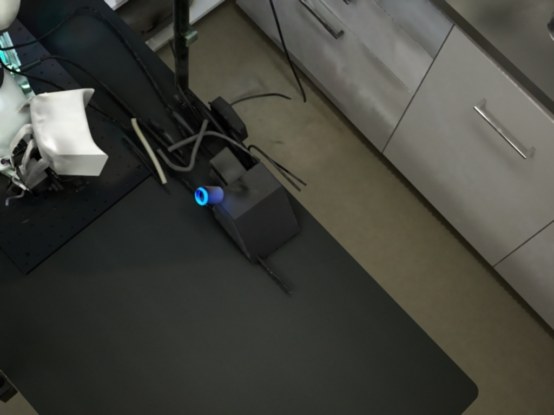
The estimated width of the dark grey angular box @ x=245, y=206 is 13 centimetres.
Measured point to point, the dark grey angular box @ x=245, y=206 and the white curved block @ x=70, y=151 are 31 centimetres apart.
